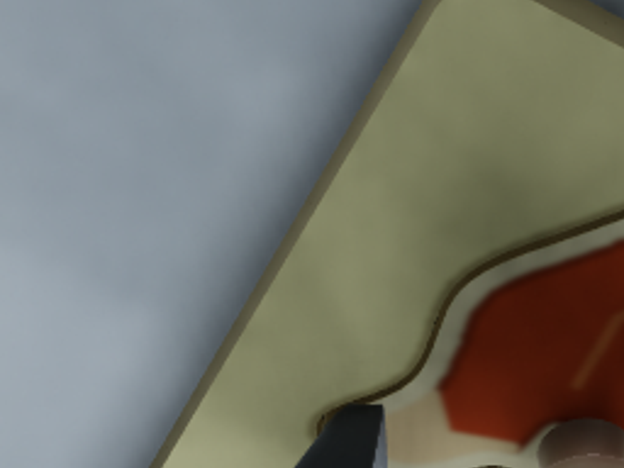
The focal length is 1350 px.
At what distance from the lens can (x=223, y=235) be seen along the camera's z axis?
0.102 metres

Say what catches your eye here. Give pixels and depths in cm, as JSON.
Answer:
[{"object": "animal puzzle board", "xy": [469, 101], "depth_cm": 8.8}]

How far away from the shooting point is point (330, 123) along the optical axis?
0.315ft

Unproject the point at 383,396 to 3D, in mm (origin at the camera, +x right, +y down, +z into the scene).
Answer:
(5, 12, 102)

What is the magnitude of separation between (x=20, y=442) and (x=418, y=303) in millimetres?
39

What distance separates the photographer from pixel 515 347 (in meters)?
0.098

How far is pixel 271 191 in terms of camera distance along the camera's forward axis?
3.93 inches

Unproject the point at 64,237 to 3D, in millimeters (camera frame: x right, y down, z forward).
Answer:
(-18, 0, 104)

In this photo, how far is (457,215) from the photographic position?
9.3cm

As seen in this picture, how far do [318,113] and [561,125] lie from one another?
0.018m

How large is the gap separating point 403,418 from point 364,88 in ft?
0.085

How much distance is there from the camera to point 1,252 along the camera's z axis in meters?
0.105

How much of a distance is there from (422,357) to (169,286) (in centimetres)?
2.0

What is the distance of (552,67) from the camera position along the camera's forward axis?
86 mm

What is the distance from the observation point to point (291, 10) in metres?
0.092
